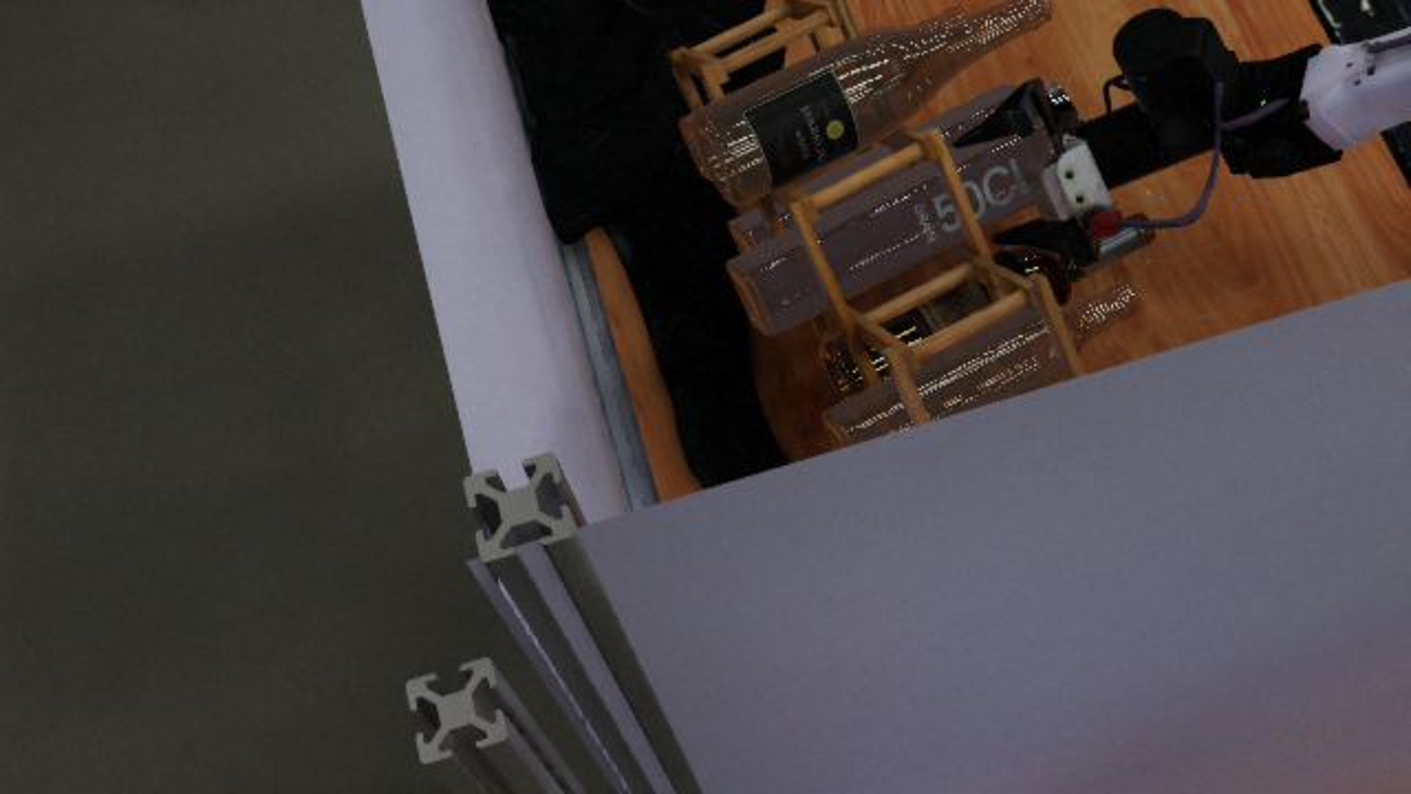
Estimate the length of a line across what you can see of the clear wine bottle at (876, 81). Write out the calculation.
Real size: about 7.7 cm
Opposite edges: (855, 37), (898, 127)
Apparent size = sqrt((898 - 855)^2 + (127 - 37)^2) = 100 px
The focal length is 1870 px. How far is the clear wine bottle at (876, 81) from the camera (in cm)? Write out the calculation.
Distance = focal length * real size / apparent size = 1870 * 7.7 / 100 = 144.0 cm
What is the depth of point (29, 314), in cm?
267.3
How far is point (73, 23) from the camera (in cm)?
290.6
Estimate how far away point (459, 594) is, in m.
2.400
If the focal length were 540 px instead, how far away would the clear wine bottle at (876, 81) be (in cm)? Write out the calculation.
Distance = focal length * real size / apparent size = 540 * 7.7 / 100 = 41.6 cm
